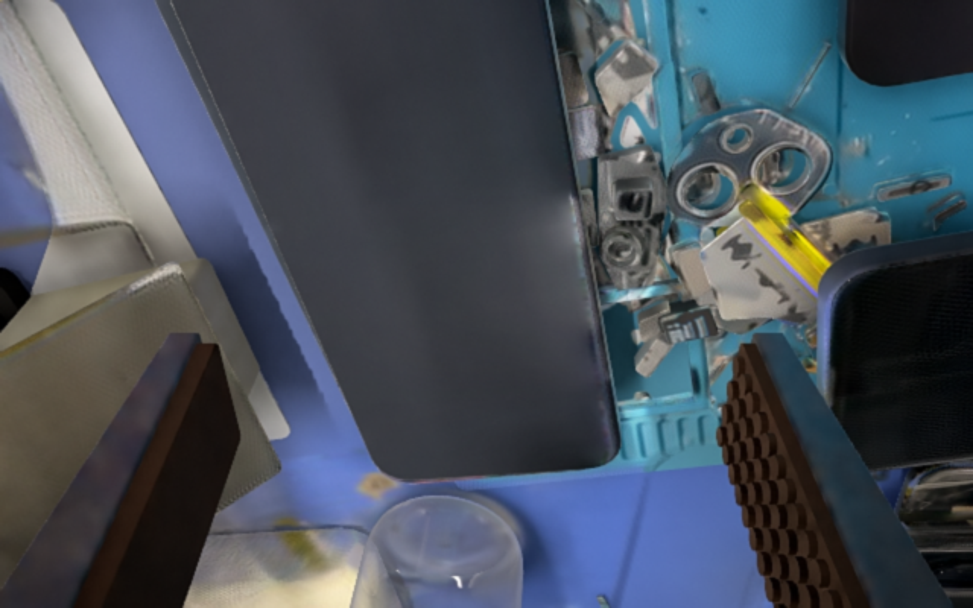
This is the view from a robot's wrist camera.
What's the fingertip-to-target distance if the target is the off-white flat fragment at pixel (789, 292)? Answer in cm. ~10.8 cm.
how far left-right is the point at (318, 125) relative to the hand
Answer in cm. 3.4 cm to the left.
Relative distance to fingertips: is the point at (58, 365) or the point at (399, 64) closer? The point at (399, 64).
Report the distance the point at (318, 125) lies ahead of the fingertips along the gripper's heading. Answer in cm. ~5.4 cm.
